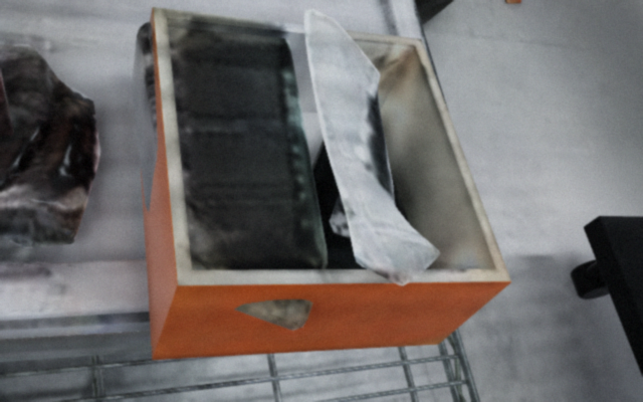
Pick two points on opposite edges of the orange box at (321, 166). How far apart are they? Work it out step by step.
Actual size ≈ 14.4 cm
Opposite edges: (313, 9), (332, 349)
Apparent size = √((332 − 313)² + (349 − 9)²) = 341 px
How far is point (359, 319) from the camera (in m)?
0.293
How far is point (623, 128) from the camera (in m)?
1.028
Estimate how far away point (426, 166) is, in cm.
34.3
